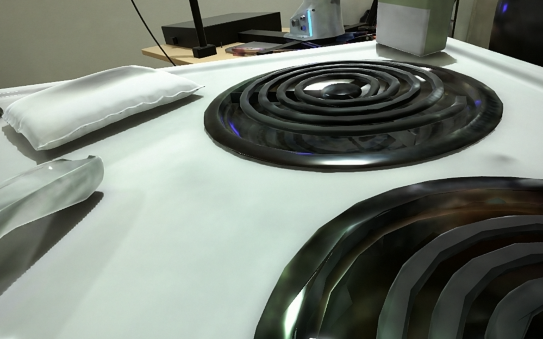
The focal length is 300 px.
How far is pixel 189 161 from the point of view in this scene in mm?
201

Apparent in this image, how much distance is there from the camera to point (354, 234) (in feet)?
0.409

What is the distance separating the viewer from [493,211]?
0.437 feet

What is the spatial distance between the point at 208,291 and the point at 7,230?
90mm

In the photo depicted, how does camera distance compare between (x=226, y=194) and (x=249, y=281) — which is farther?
(x=226, y=194)

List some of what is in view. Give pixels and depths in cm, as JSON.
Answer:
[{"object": "white rectangular pouch", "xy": [43, 110], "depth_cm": 24.9}, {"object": "stove coil", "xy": [410, 283], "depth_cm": 9.2}]

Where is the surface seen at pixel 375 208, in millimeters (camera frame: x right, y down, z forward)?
(46, 17, 133)

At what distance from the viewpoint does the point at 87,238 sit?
147 mm

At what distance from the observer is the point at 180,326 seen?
0.103 meters

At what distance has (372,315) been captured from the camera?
0.114 metres

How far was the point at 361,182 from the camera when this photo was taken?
158 mm

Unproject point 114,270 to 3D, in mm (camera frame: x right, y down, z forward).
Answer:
(-66, 43, 128)

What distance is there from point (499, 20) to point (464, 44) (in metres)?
0.040

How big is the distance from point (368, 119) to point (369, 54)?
0.213 meters

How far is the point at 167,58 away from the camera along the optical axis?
1313 mm

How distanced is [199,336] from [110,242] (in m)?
0.071

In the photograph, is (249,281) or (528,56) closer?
(249,281)

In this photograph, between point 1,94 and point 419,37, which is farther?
point 1,94
